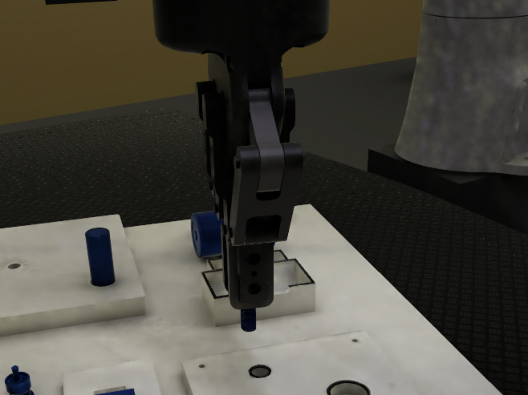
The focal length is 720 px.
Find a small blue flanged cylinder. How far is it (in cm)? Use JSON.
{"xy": [18, 393], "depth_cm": 38.0}
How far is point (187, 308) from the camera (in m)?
0.473
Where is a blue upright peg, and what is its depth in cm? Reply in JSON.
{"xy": [98, 235], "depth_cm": 46.2}
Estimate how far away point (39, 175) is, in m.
0.752
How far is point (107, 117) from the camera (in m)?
0.958
